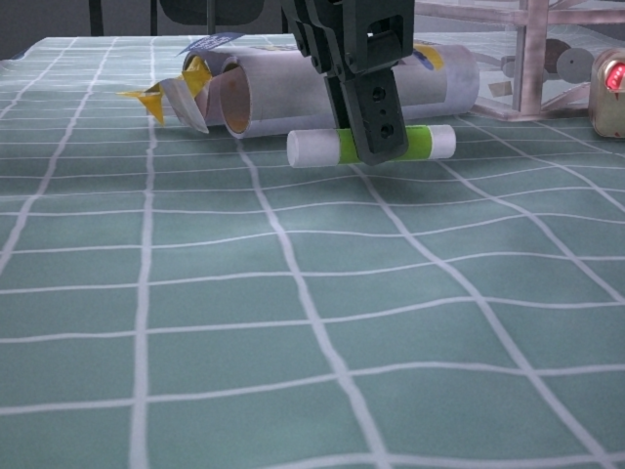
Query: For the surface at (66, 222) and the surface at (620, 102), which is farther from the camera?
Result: The surface at (620, 102).
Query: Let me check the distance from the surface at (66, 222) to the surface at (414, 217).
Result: 136 millimeters.
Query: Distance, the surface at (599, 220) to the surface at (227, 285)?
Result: 155 millimeters.
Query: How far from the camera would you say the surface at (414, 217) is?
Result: 356 millimeters.
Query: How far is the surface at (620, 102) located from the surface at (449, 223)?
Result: 199 millimeters.
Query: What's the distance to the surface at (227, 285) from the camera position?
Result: 279 millimeters.
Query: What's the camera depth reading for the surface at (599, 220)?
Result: 346 millimeters.
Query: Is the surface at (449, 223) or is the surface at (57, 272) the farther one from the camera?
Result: The surface at (449, 223).
